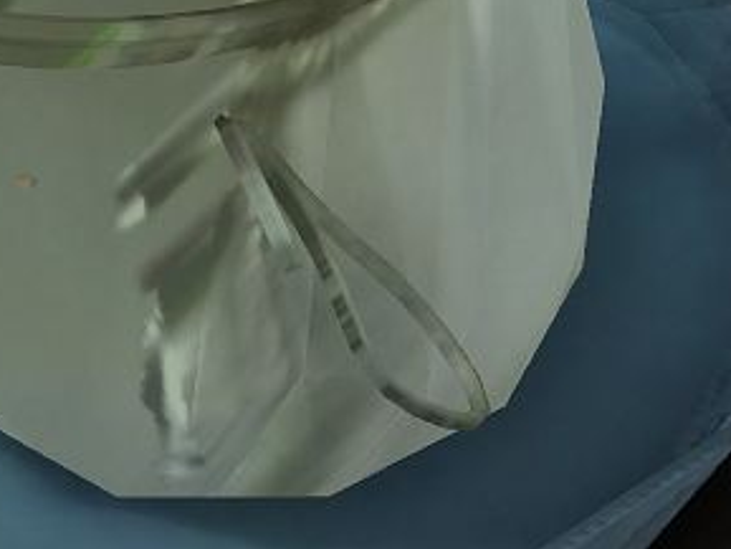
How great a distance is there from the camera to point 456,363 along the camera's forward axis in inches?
7.64

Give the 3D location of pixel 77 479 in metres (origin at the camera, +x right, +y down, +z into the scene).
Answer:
(-0.033, 0.023, 0.221)

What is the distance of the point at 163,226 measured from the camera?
0.603 ft

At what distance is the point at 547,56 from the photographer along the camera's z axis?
0.20 m

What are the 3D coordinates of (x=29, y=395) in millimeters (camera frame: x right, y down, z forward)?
(-36, 13, 209)

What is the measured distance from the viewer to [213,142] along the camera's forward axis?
17.7cm

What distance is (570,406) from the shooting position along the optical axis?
0.23 m

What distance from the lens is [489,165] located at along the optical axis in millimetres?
202

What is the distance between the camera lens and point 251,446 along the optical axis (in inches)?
8.25

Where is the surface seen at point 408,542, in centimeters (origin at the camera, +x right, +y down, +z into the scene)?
(0.5, 3.0, 21.3)

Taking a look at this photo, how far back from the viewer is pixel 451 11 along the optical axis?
0.593ft

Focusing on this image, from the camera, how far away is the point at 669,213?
24.5 cm

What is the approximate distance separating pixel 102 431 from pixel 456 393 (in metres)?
0.04
